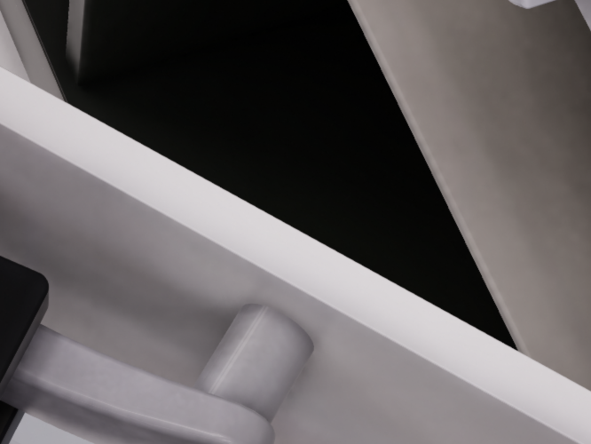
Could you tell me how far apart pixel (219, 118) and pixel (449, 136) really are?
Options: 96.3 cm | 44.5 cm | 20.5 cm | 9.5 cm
20.5 cm
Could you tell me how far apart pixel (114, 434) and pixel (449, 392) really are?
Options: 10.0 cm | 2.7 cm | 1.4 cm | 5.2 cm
5.2 cm
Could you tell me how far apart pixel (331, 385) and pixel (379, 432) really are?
1.3 cm
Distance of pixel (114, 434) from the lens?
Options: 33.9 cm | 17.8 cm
33.9 cm
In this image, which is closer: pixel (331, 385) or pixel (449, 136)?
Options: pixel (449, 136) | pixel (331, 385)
pixel (331, 385)
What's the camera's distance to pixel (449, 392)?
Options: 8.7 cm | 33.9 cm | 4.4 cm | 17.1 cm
33.9 cm
